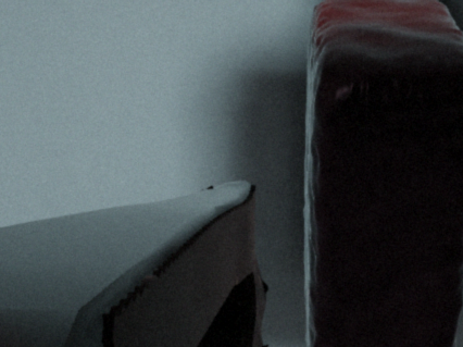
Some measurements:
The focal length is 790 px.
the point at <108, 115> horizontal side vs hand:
left
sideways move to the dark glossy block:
left 0.5 cm
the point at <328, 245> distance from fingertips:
2.0 cm
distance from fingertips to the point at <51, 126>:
8.2 cm
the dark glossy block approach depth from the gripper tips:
1.2 cm
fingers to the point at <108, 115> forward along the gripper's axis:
5.4 cm
